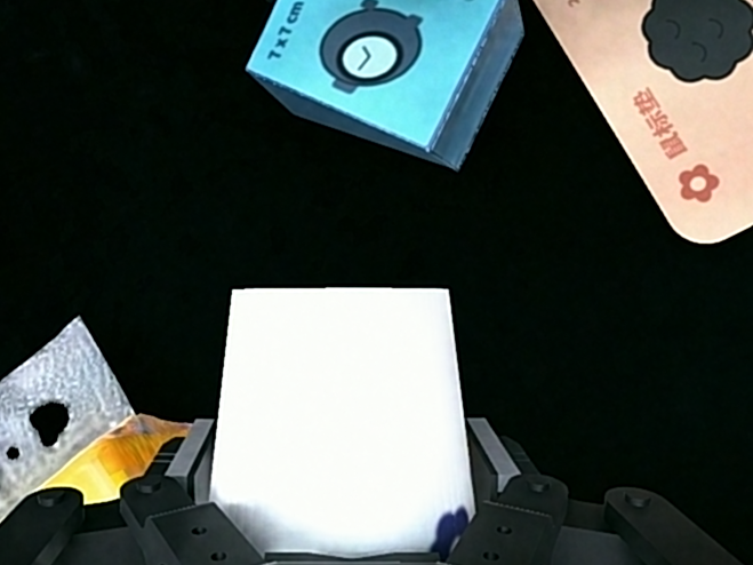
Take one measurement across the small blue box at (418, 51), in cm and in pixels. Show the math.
Physical size: about 10.7 cm
Opposite edges: (275, 2), (502, 81)
Apparent size = sqrt((502 - 275)^2 + (81 - 2)^2) = 240 px
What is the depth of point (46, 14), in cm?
42.8
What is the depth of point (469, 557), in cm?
11.8
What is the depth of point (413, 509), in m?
0.145
